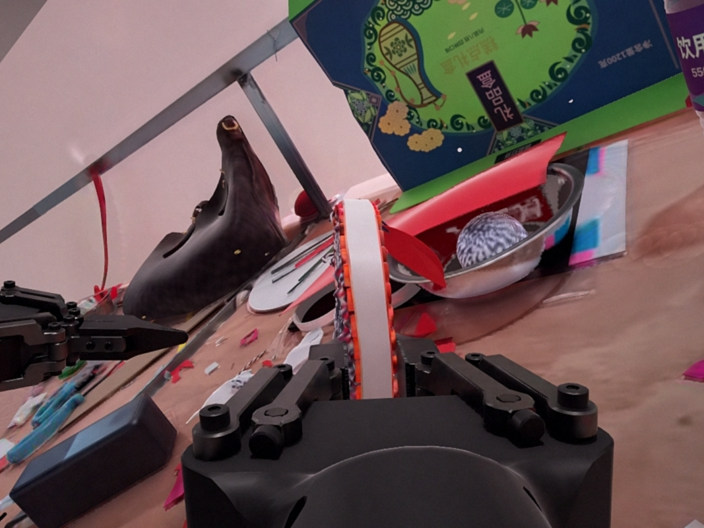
(1) What's the z-distance of the cardboard strip near (117,379) from the camera? Reply in plain English.
Solution: It's 73.7 cm away.
(2) what depth is the black power bank near (88,478) at
Reply in plain English.
Solution: Estimated at 46.3 cm.
(3) What distance separates the rounded woven block near (371,242) from the camera? Reply in plain English.
Solution: Its depth is about 20.4 cm.
(4) What's the camera depth reading for the surface at (637,87)? Reply in plain English.
Solution: Depth: 59.3 cm.
